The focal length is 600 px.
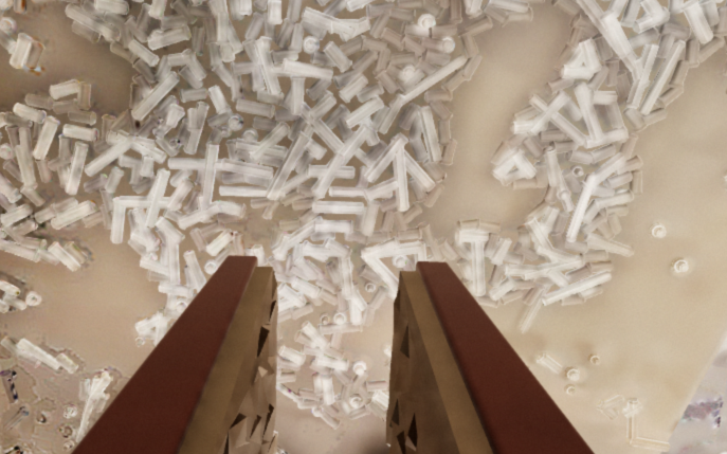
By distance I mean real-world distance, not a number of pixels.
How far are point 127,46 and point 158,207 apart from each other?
42 millimetres

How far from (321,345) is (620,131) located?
3.88 inches

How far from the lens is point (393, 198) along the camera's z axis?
164mm

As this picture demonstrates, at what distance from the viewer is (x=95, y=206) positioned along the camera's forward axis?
160 mm

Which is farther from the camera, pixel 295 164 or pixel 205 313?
pixel 295 164

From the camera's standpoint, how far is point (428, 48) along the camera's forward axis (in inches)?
6.05

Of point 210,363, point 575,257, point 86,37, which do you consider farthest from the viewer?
point 575,257

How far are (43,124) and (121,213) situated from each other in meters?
0.031

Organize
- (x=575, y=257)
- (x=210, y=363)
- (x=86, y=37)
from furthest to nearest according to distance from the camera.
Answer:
(x=575, y=257), (x=86, y=37), (x=210, y=363)

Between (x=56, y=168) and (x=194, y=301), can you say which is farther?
(x=56, y=168)

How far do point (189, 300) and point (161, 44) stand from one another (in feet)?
0.230

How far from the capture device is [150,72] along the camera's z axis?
0.497 ft

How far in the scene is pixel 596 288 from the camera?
17.5 centimetres

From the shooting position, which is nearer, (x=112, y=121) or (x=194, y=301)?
(x=194, y=301)

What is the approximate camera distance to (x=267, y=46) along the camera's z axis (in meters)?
0.149

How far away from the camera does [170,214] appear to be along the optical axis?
16.2 cm

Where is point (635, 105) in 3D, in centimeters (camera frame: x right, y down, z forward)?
(6.8, -3.0, 15.8)

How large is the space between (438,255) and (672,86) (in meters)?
0.072

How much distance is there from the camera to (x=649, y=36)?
15.6cm

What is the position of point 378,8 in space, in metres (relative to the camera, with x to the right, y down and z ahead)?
(0.003, -0.054, 0.150)

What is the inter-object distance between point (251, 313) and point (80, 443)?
0.073 feet

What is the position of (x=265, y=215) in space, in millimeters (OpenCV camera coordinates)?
(-27, -3, 164)

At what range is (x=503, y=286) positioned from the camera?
173 millimetres
